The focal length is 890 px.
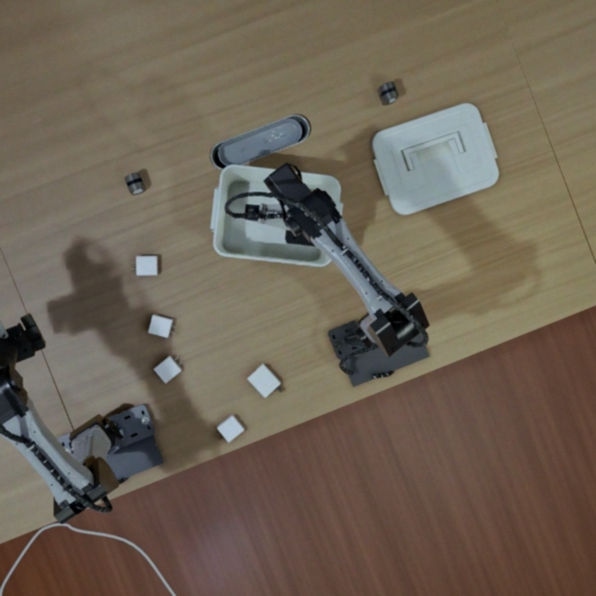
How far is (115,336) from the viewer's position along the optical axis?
6.285 feet

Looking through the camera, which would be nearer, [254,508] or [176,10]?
[176,10]

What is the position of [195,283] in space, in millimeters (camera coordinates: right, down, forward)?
(-222, -31, 1925)

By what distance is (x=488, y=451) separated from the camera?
2.681 m

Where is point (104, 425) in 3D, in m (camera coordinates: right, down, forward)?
(-0.386, 0.254, 1.775)

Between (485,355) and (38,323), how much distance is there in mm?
1364

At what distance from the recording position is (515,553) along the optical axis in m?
2.688

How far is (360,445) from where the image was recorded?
8.714 ft

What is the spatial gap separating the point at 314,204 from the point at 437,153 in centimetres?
54.9

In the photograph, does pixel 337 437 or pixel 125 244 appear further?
pixel 337 437

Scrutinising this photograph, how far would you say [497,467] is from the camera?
268.3cm

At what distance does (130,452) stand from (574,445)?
1.437 m

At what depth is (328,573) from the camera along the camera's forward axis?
2653 millimetres

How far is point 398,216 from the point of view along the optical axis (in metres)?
1.952

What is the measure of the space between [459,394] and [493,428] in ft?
0.476

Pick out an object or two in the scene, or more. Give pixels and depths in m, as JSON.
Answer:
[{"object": "white charger", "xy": [259, 380], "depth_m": 1.908}, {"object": "grey clip", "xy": [393, 94], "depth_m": 1.900}, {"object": "white box lid", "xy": [467, 156], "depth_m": 1.949}, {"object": "grey oval tray", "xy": [287, 130], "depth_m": 1.962}]

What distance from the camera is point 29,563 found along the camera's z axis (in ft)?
8.523

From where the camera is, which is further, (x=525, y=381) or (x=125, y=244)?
(x=525, y=381)
